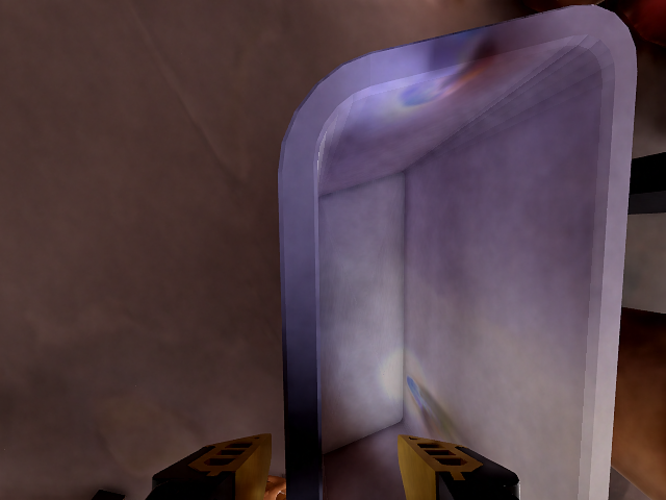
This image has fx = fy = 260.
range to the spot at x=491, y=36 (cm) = 11.7
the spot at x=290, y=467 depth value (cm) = 11.7
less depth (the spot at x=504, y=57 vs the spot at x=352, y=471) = spot at x=504, y=57
